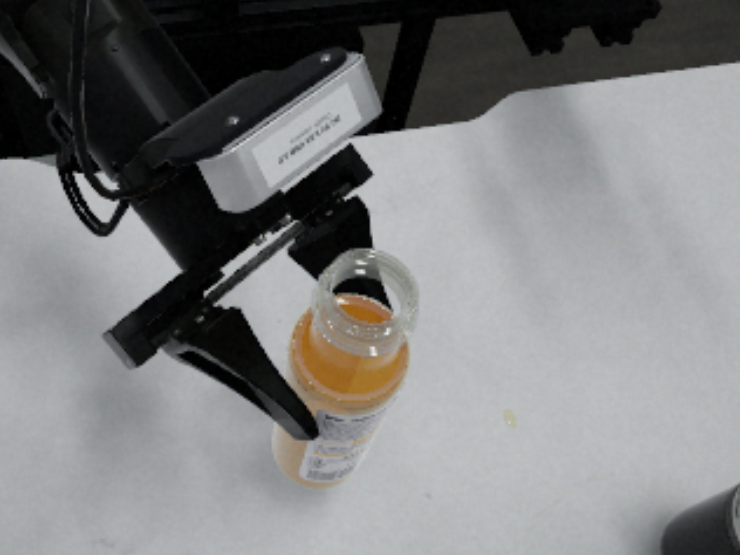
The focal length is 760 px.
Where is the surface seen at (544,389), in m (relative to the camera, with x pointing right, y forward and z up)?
(0.119, 0.533, -0.078)

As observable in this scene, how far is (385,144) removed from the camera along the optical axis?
623 mm

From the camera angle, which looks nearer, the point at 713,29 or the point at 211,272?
the point at 211,272

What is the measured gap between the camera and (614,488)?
505mm

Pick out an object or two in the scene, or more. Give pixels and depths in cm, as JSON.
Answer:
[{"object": "orange juice bottle", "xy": [380, 300], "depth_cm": 31.9}]

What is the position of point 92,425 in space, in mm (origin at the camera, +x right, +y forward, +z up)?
(-176, 468, -94)

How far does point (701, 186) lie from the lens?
0.651m

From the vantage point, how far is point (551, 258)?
0.590 m

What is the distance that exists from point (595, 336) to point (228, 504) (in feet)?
0.938

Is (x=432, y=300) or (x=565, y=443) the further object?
(x=432, y=300)

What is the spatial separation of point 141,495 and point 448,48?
1.520 meters

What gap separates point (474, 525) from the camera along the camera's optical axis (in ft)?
1.563

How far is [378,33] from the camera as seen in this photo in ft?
5.825

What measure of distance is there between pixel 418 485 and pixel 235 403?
128 millimetres

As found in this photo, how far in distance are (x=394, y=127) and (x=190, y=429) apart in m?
0.736

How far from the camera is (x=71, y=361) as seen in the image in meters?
0.487

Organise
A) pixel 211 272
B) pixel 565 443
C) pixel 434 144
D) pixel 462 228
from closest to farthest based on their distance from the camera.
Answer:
1. pixel 211 272
2. pixel 565 443
3. pixel 462 228
4. pixel 434 144

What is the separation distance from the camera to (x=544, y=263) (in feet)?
1.926
